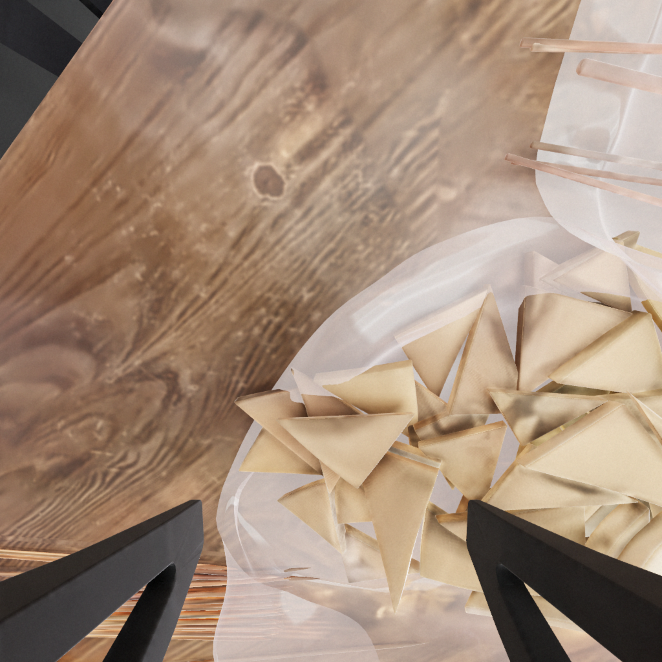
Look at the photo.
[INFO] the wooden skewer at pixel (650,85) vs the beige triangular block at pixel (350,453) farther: beige triangular block
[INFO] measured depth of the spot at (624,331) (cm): 11.9
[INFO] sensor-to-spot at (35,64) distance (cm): 54.3
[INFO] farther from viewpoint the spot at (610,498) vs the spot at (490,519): spot at (610,498)
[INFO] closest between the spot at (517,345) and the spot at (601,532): spot at (601,532)
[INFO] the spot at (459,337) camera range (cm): 14.0
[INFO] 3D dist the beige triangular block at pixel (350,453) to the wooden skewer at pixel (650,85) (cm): 13.9
